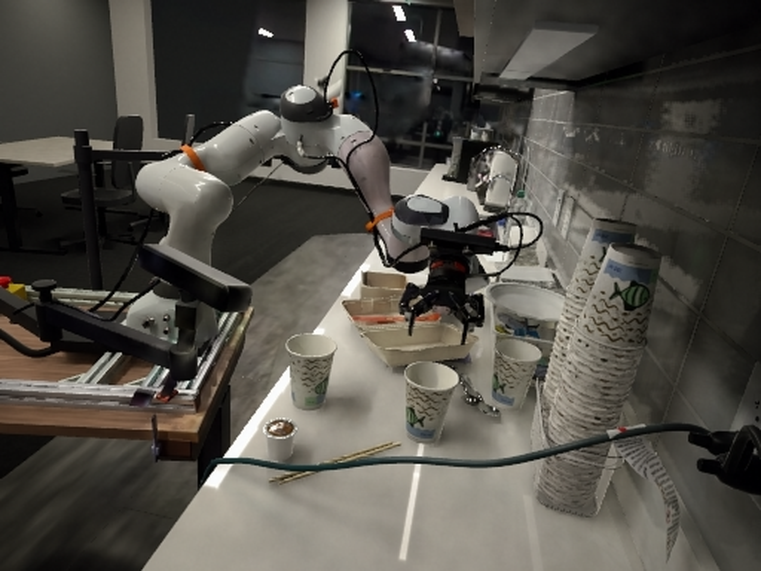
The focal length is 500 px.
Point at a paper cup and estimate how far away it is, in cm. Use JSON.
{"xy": [303, 351], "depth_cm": 90.9}
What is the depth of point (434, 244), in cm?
88.7
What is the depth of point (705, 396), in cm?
58.5
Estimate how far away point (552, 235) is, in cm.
165.0
